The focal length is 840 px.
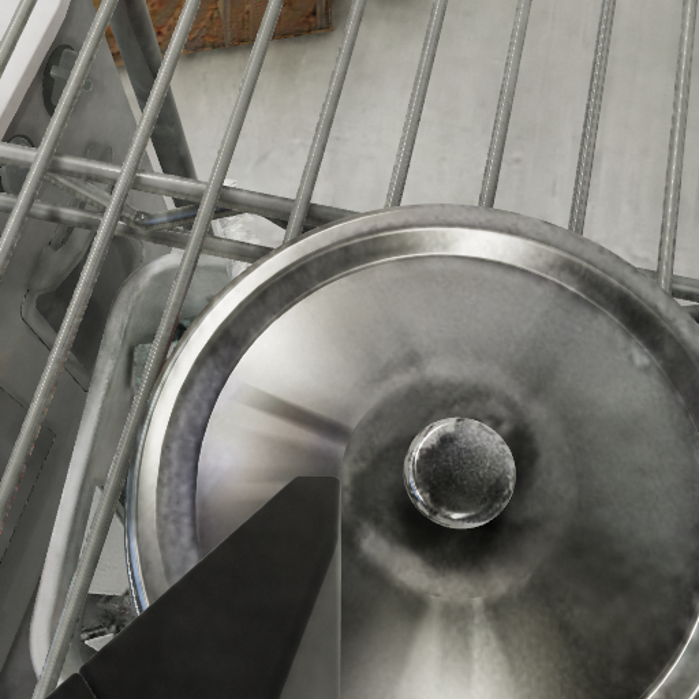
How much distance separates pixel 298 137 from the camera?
41.95 inches

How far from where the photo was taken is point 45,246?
2.053 ft

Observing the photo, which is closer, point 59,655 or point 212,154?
point 59,655

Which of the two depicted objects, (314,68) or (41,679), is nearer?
(41,679)

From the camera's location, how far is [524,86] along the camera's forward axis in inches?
43.12

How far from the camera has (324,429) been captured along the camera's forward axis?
0.13m

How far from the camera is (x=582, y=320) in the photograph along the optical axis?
141 millimetres

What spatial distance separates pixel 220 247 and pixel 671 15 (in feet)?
3.69

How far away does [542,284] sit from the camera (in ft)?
0.47

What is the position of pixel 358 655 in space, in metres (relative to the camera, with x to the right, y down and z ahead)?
(0.001, 0.044, 0.121)

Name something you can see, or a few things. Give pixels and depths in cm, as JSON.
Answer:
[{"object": "silver pot", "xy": [135, 605], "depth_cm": 12.4}]

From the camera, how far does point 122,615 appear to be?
2.018ft

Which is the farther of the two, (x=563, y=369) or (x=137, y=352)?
(x=137, y=352)

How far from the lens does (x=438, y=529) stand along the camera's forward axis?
12.6 cm

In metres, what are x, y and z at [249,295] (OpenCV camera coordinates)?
(-0.017, -0.009, 0.140)

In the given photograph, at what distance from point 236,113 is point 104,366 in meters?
0.49

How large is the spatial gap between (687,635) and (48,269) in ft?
1.89

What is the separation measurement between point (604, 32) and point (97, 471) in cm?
53.0
